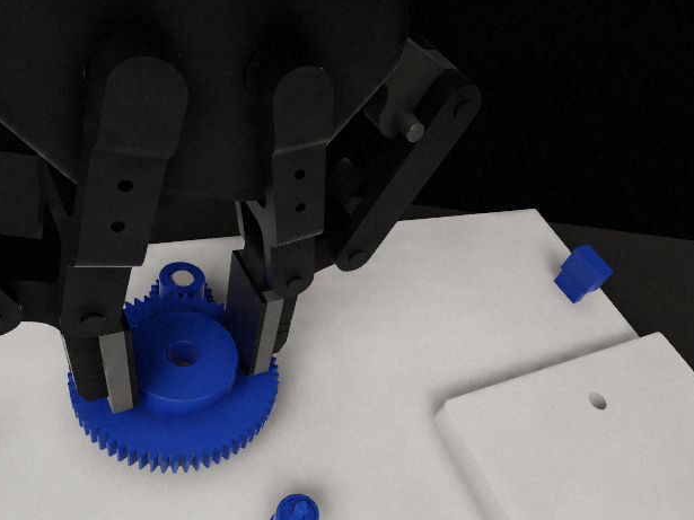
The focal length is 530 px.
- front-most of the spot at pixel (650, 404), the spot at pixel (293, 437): spot at pixel (293, 437)
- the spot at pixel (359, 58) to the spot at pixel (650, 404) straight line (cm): 21.0
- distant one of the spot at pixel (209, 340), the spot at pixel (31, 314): spot at pixel (209, 340)
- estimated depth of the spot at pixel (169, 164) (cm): 11.0
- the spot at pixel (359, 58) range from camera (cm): 11.4
